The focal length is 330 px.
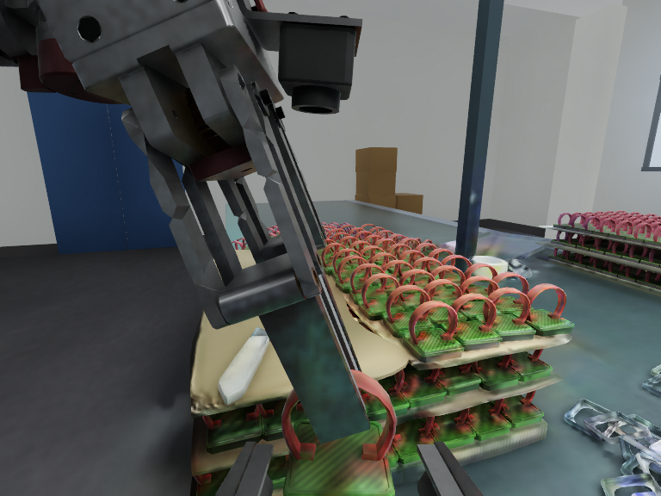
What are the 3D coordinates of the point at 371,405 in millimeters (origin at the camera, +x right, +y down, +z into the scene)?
(38, 147, 307)

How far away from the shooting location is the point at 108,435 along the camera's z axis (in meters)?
1.328

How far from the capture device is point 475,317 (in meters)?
0.370

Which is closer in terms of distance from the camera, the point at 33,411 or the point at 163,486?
the point at 163,486

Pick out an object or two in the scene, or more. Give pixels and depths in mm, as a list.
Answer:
- white flat bar [250, 357]: 295 mm
- green square block [417, 342]: 311 mm

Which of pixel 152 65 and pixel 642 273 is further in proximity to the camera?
pixel 642 273

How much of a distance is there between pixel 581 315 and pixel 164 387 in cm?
172.1

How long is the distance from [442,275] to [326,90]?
0.408 meters

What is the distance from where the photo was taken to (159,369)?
176.6 cm

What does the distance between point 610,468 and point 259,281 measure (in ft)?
1.447

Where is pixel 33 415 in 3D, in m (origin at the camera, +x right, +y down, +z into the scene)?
(-1.298, 0.733, 1.439)

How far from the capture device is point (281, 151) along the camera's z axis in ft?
0.428

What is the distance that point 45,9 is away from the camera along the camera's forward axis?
0.244 ft

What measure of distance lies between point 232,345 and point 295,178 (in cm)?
24.7

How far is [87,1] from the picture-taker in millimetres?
74

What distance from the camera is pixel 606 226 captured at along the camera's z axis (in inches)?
40.89

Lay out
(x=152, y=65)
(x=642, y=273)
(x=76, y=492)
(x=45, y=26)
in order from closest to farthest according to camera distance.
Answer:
1. (x=152, y=65)
2. (x=45, y=26)
3. (x=642, y=273)
4. (x=76, y=492)

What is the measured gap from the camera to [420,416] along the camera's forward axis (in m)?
0.308
